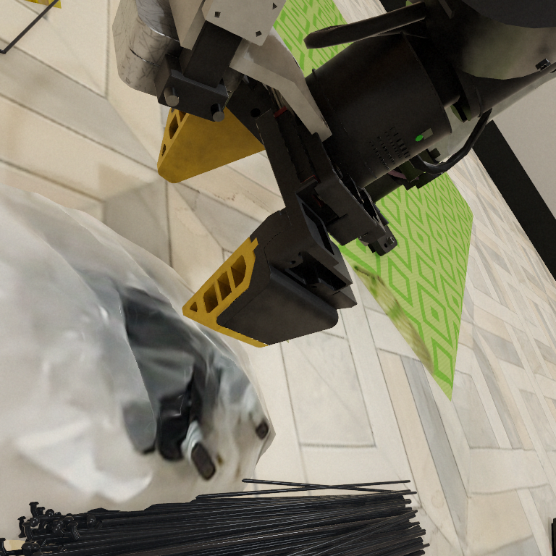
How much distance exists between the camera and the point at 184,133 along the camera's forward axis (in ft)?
0.84

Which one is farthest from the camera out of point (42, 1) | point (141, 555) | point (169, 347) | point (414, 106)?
point (42, 1)

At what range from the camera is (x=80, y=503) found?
8.91 inches

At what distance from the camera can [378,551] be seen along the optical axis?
342 mm

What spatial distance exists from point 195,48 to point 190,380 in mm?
188

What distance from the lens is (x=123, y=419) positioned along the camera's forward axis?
24.3 cm

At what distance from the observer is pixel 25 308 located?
0.746 feet

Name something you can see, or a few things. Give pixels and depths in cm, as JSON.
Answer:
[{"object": "black spoke", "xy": [11, 45], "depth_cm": 34.0}]

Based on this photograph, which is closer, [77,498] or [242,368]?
[77,498]

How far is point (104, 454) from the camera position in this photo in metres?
0.23

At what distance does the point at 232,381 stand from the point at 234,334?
0.406 feet

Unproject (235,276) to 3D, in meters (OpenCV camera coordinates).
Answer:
(-0.018, 0.000, 0.194)

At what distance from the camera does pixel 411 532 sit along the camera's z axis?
38.3cm

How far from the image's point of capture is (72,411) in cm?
22.4

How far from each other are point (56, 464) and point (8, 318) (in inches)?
2.83

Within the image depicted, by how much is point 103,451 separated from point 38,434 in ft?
0.11

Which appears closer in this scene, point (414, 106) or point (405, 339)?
point (414, 106)

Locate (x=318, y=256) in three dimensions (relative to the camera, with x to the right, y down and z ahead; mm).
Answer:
(15, -8, 173)
